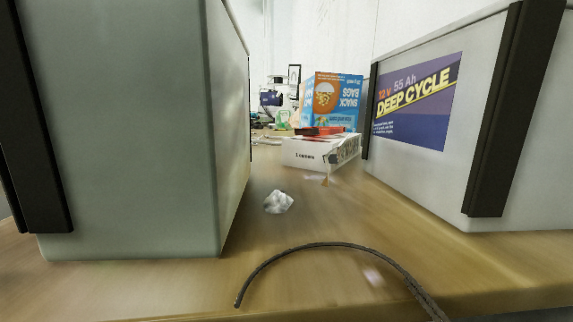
[INFO] the surface at (518,218) depth (centimetres): 20
[INFO] more remote of the surface at (387,112) and the surface at (93,88): surface at (387,112)
[INFO] the thin dark wires at (424,293) depth value (centimetres): 12
[INFO] distance from camera to the surface at (58,103) (centimetres): 13
[INFO] closest to lens, the surface at (277,224) or the surface at (108,153): surface at (108,153)
